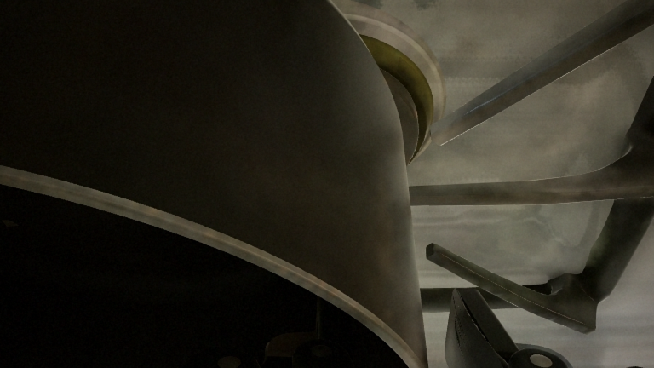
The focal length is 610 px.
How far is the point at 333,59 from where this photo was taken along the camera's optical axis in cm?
12.3

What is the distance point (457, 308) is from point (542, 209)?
137 mm

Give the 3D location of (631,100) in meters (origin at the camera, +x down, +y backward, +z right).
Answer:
(-0.029, -0.215, 0.107)

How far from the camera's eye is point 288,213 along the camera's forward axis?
0.088 metres

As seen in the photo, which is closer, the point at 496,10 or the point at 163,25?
the point at 163,25

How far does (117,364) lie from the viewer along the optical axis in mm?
234

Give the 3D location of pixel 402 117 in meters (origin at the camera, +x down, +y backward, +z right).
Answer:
(-0.024, -0.217, 0.027)

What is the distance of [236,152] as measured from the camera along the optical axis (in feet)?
0.287

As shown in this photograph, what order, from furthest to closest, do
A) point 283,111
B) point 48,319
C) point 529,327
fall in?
point 529,327
point 48,319
point 283,111

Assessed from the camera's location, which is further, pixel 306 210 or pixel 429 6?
pixel 429 6

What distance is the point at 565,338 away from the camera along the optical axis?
33.4 centimetres

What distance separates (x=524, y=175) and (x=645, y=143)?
53mm

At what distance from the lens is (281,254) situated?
0.273ft

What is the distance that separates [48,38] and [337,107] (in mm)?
52

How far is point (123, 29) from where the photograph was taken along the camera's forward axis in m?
0.089

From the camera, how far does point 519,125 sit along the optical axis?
24.0 centimetres

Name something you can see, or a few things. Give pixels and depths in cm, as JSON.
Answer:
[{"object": "grate", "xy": [612, 253], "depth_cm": 27.2}]
